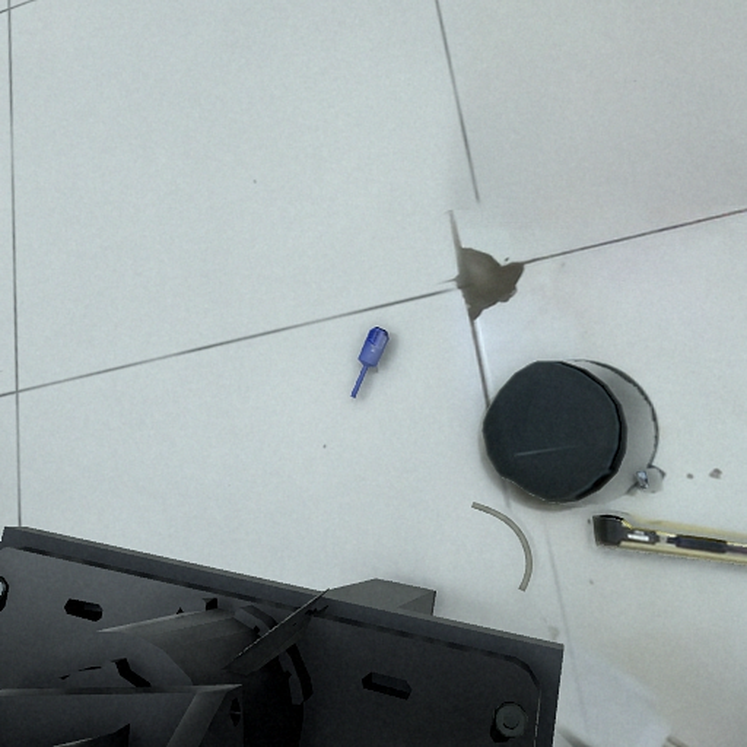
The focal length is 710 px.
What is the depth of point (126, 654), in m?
0.176
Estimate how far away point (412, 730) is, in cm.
21.0
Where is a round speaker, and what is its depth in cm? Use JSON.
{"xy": [528, 425], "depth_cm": 46.5}
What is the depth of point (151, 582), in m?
0.241
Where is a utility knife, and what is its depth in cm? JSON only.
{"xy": [622, 539], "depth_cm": 46.8}
